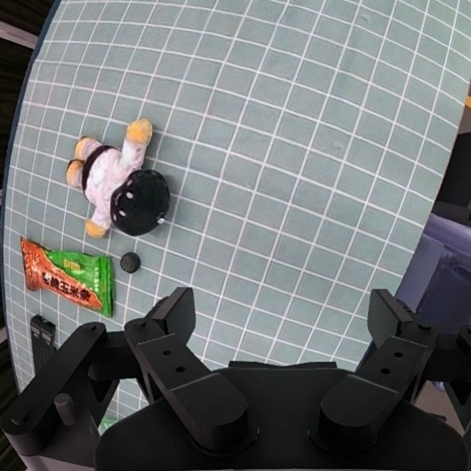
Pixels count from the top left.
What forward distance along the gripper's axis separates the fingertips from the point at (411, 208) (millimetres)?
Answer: 251 mm
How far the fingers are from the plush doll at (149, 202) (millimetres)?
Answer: 247 mm
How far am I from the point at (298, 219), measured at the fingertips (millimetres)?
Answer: 256 mm
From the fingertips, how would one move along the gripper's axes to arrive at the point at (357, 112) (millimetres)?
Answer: 98 mm to the right; 146 mm up; 253 mm forward
